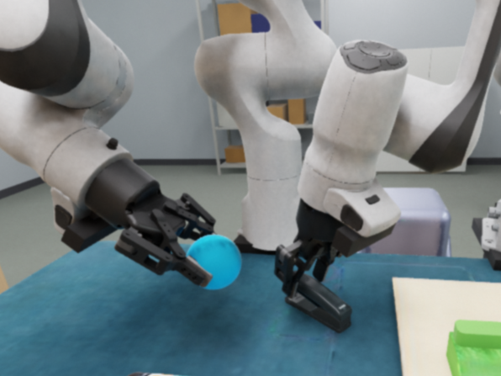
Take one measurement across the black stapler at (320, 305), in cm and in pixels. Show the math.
Real span ≈ 5.1 cm
Edge pixels: (313, 318), (330, 290)
Span in the image = √((330 − 313)² + (318 − 290)²) = 33 px
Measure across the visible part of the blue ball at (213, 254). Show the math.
Real span ≈ 6.6 cm
Edge pixels: (203, 236), (229, 284)
Span in the image = √((229 − 203)² + (284 − 236)²) = 55 px
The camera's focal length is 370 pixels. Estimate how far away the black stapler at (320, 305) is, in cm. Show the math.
Depth = focal length × real span ÷ span in the image = 370 × 5.1 ÷ 33 = 57.2 cm
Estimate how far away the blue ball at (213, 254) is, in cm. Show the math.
Depth = focal length × real span ÷ span in the image = 370 × 6.6 ÷ 55 = 44.4 cm
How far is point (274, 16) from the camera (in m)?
0.59
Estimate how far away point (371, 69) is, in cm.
35.7
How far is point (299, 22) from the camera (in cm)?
60.3
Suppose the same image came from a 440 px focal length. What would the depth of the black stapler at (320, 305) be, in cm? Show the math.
Depth = focal length × real span ÷ span in the image = 440 × 5.1 ÷ 33 = 68.0 cm
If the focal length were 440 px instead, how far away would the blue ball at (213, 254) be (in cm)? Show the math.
Depth = focal length × real span ÷ span in the image = 440 × 6.6 ÷ 55 = 52.8 cm
